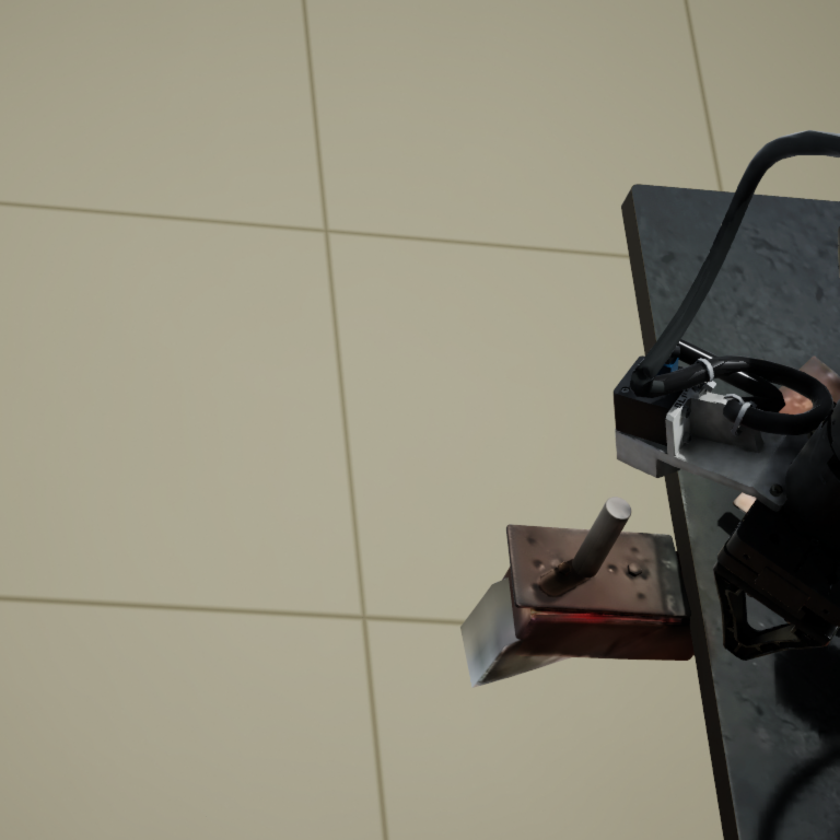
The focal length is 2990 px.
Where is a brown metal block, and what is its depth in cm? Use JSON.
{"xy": [623, 610], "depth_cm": 158.8}
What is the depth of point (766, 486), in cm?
135.7
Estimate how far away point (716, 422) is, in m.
1.374
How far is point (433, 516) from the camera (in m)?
2.610
